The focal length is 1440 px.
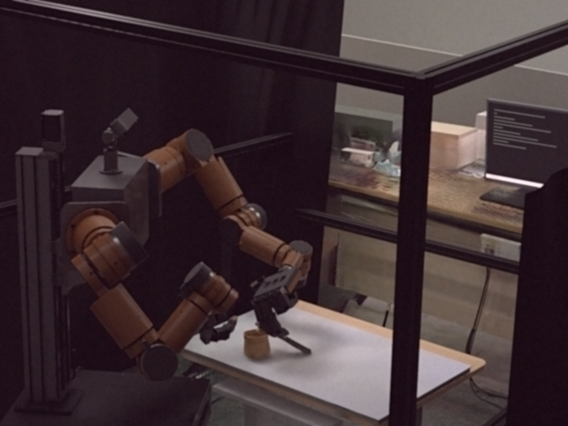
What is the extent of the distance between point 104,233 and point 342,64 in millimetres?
1414

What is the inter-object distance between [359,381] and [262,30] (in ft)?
5.591

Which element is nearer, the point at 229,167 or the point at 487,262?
the point at 487,262

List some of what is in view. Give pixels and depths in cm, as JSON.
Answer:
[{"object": "tan holder", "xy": [260, 344], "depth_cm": 446.7}]

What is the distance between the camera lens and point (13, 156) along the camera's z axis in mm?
4987

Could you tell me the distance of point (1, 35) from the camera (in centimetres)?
475.5

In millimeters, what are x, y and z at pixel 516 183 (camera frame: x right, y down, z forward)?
(955, -122, 5910)

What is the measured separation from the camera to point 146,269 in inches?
225.04

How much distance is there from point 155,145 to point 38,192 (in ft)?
3.879

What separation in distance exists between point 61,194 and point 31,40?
66.6cm

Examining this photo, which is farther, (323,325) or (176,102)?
(176,102)

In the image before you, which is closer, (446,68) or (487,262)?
(446,68)

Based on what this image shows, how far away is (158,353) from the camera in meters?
3.880

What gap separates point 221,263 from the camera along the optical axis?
19.727ft

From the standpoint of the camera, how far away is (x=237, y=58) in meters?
2.935

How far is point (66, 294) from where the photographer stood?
181.61 inches

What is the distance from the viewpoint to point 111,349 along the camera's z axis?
566.3cm

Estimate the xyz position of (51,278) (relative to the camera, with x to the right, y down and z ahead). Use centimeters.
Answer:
(-72.2, 20.4, 446.9)
